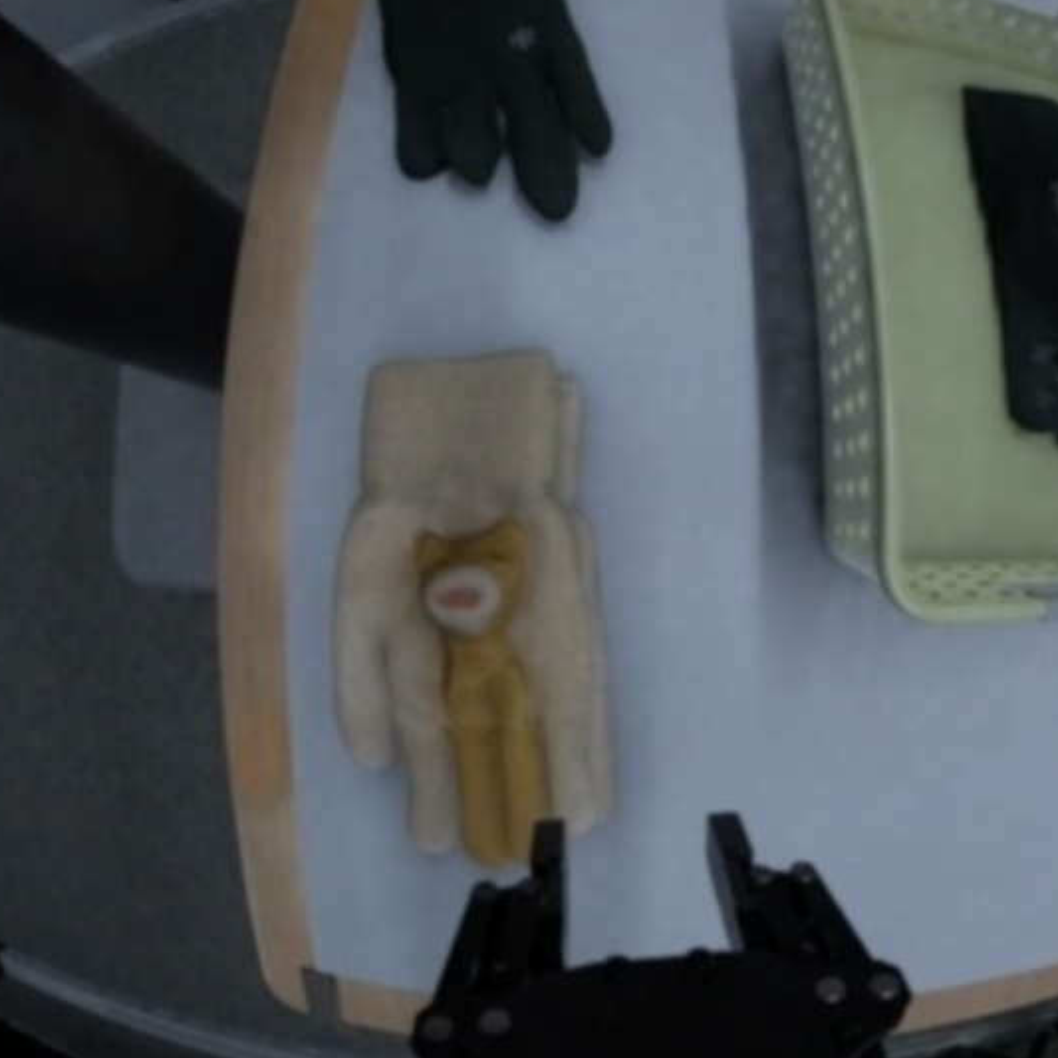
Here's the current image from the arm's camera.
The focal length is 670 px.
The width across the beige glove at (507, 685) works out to 9.2 cm.
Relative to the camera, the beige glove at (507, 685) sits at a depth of 22.2 cm.
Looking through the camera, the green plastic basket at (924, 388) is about 25.0 cm away.
